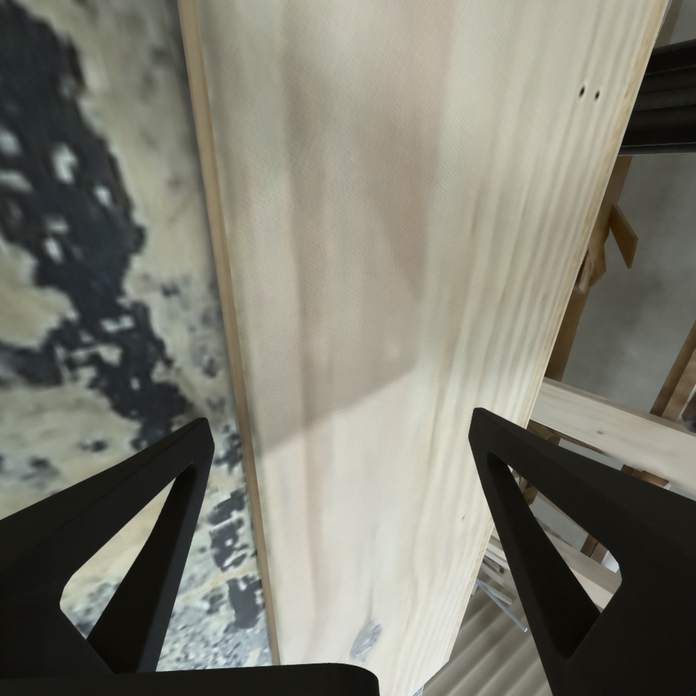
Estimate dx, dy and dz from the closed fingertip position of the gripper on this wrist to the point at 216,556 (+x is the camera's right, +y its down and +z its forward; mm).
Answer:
(-55, 64, 30)

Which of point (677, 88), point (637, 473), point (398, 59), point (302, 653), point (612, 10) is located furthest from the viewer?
point (637, 473)

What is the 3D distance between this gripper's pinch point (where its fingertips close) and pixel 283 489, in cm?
3.5

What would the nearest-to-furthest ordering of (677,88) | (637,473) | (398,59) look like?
(398,59) → (677,88) → (637,473)

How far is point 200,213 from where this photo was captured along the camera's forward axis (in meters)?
0.093

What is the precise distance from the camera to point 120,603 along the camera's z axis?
83mm

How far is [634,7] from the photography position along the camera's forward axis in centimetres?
12.8

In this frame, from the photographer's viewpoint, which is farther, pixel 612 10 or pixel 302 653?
pixel 302 653

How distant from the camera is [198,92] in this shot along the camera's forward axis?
0.246ft

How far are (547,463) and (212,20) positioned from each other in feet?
0.376

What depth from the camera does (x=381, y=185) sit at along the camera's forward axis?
9.9cm

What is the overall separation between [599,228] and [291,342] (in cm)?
150.5

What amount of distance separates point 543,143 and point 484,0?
0.054 m

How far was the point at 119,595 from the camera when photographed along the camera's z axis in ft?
0.276

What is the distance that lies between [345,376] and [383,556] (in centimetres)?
13.2

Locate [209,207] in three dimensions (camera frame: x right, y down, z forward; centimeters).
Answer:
(-3.6, -3.7, 8.9)

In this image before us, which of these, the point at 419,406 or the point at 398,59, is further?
the point at 419,406

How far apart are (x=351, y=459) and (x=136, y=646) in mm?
84

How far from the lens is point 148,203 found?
86mm

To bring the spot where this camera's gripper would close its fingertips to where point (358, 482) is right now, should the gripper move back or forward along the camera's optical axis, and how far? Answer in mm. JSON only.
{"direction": "forward", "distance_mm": 34}

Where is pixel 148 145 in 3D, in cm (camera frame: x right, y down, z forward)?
(-4.8, -4.9, 8.2)

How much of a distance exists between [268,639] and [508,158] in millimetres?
269

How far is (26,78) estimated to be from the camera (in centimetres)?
6.8

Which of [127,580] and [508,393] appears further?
[508,393]

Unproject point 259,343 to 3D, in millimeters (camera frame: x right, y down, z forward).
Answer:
(-26, -1, 98)

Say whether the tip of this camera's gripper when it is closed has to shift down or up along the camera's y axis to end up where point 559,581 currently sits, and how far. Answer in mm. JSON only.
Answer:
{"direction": "down", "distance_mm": 32}

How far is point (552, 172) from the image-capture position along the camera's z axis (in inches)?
5.51
